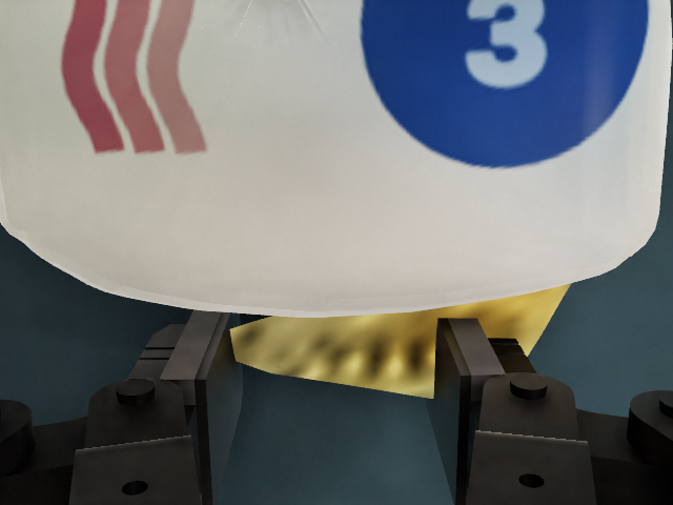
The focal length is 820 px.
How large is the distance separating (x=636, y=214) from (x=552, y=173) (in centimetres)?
1.4

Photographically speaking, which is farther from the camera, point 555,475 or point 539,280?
point 539,280

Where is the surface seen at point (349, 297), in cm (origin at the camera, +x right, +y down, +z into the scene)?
(0.2, 0.6, 11.5)

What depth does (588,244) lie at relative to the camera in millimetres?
110

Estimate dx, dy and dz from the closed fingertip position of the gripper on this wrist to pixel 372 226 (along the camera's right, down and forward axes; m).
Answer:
(0.005, -0.023, -0.040)

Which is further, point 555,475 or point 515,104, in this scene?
point 515,104

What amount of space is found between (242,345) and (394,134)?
0.055 metres

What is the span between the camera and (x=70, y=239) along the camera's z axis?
4.69 inches

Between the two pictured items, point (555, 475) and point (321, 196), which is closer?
point (555, 475)

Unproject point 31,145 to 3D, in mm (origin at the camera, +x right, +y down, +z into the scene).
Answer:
(-42, -15, 115)

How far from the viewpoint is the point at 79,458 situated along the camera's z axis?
0.281 feet

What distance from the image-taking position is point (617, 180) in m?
0.108

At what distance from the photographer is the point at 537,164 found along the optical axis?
10.6 centimetres

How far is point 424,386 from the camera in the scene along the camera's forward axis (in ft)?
0.475

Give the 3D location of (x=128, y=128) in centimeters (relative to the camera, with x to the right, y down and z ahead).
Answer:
(-2.8, -1.7, 11.1)

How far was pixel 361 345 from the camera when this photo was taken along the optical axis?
0.470ft

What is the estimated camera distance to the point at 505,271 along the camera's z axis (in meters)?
0.112

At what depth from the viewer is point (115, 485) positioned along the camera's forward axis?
0.081m

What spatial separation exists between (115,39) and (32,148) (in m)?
0.020

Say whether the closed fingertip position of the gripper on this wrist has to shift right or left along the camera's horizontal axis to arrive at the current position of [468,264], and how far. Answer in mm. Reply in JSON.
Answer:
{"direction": "right", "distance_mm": 18}

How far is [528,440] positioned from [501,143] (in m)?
0.038

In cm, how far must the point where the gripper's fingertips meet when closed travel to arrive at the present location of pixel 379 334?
1.3

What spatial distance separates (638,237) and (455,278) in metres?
0.026
